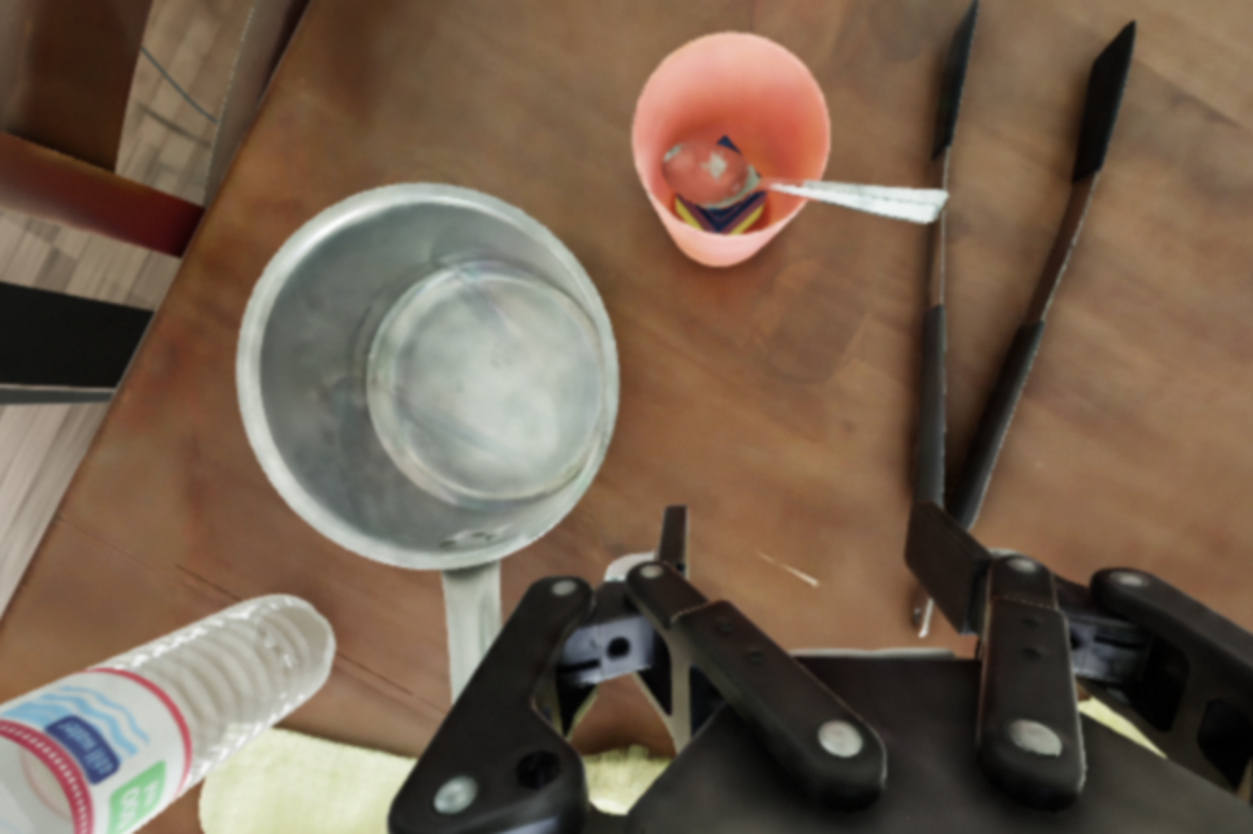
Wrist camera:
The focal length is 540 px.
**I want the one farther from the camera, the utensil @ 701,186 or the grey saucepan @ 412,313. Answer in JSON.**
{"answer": "grey saucepan"}

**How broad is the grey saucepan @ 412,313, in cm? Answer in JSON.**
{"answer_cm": 15.3}

